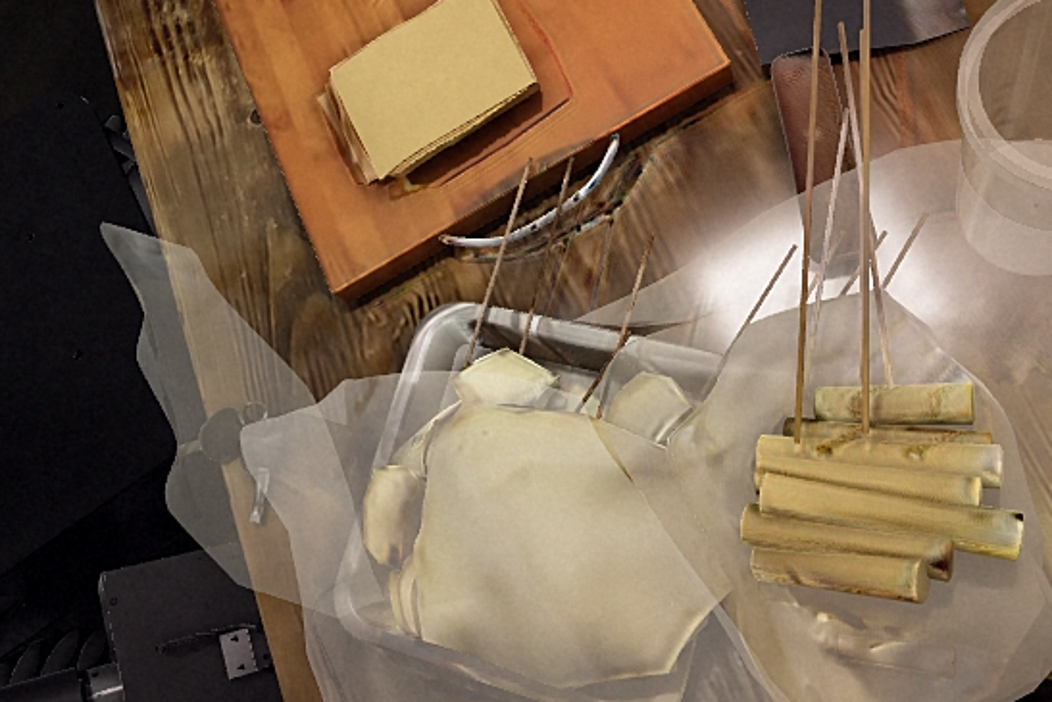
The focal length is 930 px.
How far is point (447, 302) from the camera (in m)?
0.510
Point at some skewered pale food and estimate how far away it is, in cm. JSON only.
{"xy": [504, 356], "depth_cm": 48.3}
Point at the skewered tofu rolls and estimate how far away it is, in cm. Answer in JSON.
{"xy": [829, 512], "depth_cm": 36.8}
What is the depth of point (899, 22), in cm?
50.2
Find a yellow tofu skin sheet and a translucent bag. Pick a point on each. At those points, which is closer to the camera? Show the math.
Yellow tofu skin sheet: pixel (422, 66), depth ~ 52.7 cm
Translucent bag: pixel (520, 641), depth ~ 39.4 cm
Comparison: 39.4 < 52.7
Answer: translucent bag
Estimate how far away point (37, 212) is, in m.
1.173
